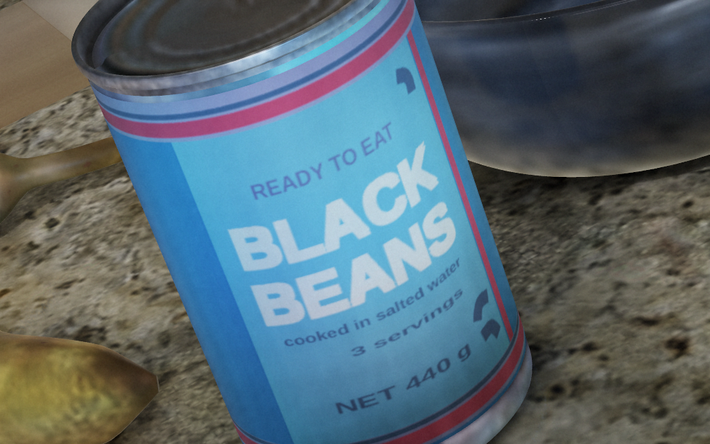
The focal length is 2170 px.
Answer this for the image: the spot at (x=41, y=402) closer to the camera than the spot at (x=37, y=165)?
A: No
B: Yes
B: Yes
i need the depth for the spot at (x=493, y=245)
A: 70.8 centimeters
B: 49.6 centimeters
B: 49.6 centimeters
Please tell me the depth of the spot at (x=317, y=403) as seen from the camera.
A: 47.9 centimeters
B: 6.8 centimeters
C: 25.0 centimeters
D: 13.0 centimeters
A: 47.9 centimeters
